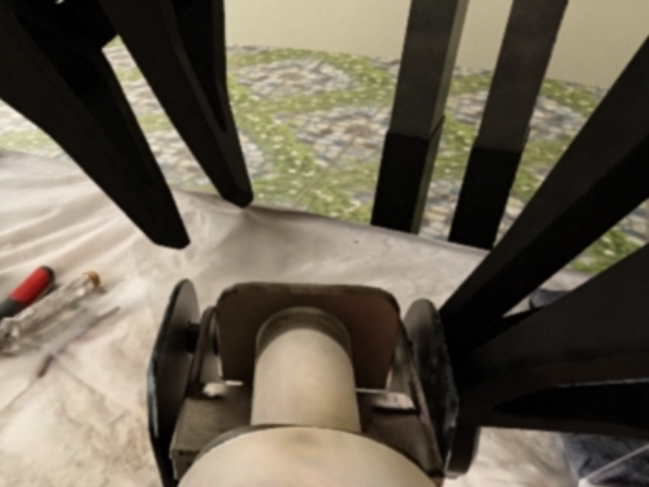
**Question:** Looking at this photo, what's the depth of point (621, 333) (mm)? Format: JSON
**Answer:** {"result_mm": 102}

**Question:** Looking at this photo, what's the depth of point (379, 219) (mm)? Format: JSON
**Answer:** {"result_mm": 846}

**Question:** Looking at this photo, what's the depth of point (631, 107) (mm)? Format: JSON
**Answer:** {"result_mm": 118}

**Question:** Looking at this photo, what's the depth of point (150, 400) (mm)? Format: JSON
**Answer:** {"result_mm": 115}

